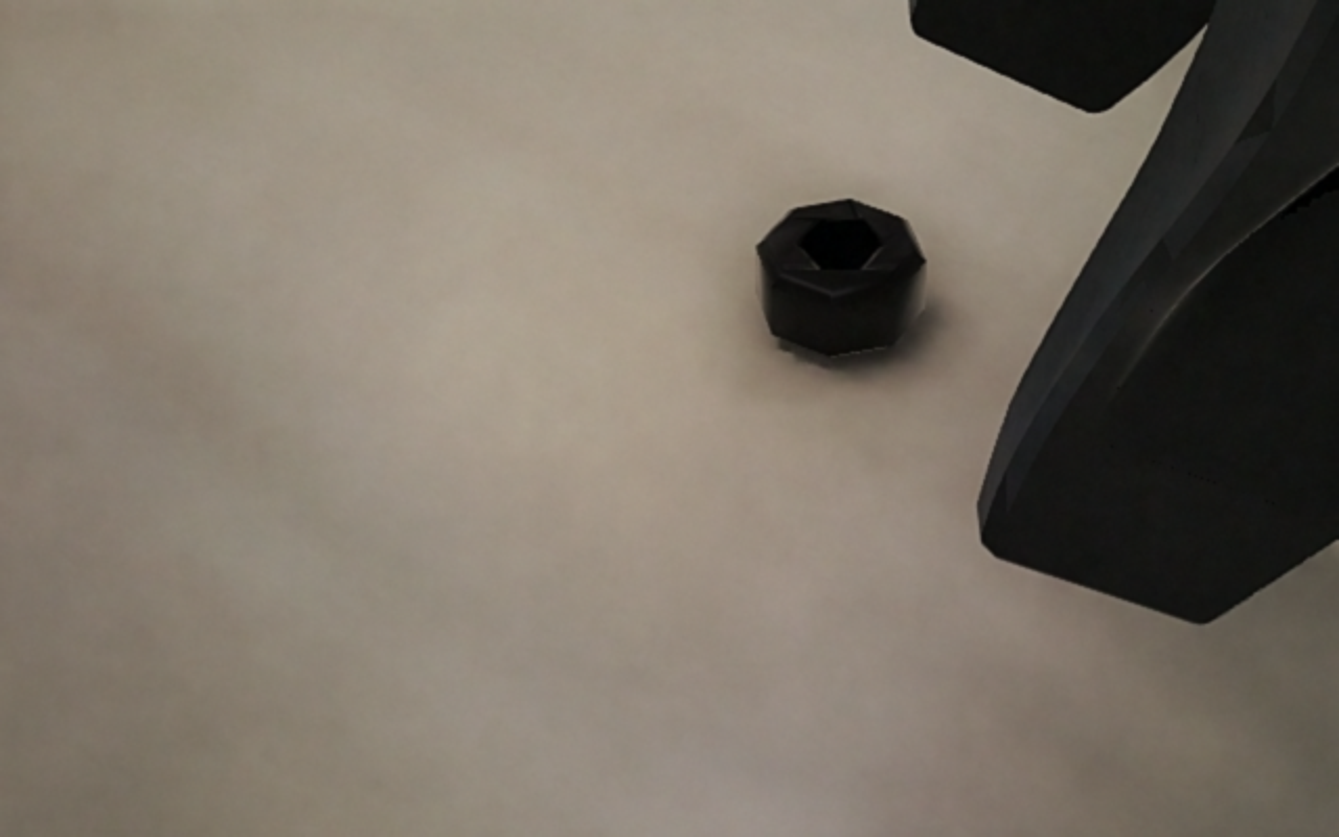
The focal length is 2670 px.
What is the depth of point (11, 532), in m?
0.286
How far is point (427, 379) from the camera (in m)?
0.302
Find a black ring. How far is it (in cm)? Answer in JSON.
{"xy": [819, 256], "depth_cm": 30.6}
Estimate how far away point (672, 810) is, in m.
0.256
